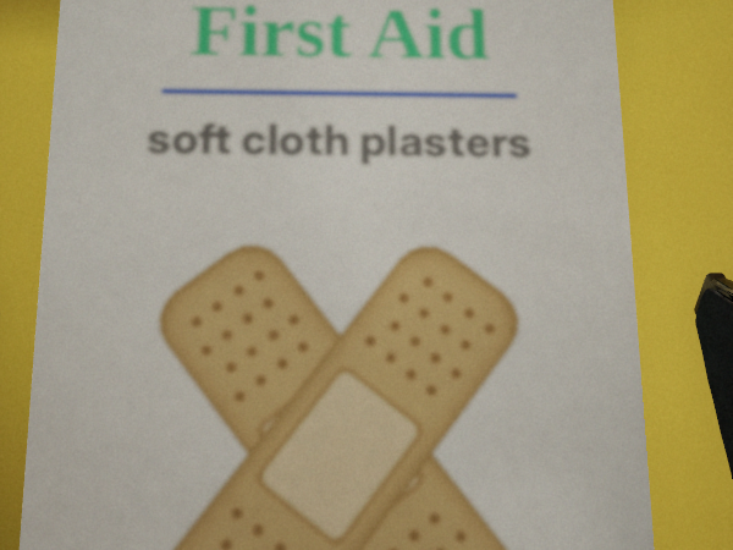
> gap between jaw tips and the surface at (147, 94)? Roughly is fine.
I estimate 3 cm.
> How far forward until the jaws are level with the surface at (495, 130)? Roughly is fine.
Close to 1 cm.
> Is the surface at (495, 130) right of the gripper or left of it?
Right, that's it.
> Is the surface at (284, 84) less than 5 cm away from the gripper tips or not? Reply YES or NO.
YES
